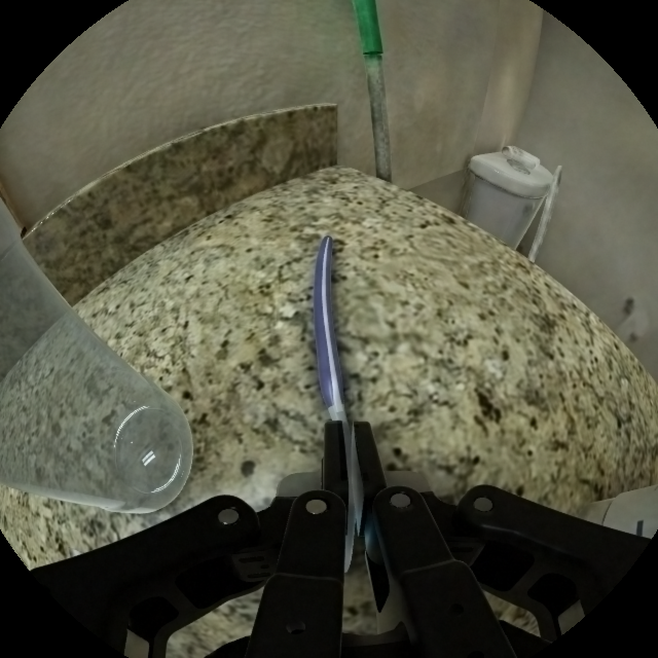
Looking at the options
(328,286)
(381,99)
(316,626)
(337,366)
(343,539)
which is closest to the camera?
(316,626)

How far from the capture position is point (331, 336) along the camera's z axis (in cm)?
12.1

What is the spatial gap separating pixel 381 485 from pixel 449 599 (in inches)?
1.44

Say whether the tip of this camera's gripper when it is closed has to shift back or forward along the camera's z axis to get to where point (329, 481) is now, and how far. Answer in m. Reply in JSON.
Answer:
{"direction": "back", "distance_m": 0.036}

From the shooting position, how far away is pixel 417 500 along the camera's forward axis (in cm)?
4.8

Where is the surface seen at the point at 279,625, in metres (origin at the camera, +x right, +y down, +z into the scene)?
(-0.007, 0.039, 0.018)

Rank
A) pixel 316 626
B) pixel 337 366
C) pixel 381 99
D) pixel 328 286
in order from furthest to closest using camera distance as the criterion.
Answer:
1. pixel 381 99
2. pixel 328 286
3. pixel 337 366
4. pixel 316 626

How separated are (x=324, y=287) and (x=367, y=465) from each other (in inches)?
3.71

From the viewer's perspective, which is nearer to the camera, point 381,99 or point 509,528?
point 509,528

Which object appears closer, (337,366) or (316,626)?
(316,626)

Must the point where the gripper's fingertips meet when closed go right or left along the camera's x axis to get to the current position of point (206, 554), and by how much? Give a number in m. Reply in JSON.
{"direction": "left", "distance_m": 0.030}

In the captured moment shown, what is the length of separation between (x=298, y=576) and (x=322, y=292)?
12.1 centimetres

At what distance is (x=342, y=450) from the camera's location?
72 mm

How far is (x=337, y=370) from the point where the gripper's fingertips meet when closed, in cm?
3.0

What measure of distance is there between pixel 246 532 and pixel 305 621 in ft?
0.080

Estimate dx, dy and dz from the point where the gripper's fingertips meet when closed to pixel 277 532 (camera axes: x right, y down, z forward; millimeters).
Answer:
(-18, 1, -50)

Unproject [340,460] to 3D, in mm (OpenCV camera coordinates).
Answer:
(3, 37, 68)

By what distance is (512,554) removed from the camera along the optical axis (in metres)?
0.037

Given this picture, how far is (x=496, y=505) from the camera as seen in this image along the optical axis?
0.041m

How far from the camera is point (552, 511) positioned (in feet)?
0.110

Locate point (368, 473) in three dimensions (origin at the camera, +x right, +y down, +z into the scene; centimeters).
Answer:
(1.0, 3.8, 6.2)

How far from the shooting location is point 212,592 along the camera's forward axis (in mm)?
37

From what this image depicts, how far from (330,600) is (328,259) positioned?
0.152 metres

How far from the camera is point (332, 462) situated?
0.067 metres

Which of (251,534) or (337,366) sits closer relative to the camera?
(251,534)

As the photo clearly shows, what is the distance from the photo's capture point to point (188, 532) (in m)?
0.036

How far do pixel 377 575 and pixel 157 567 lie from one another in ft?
0.165
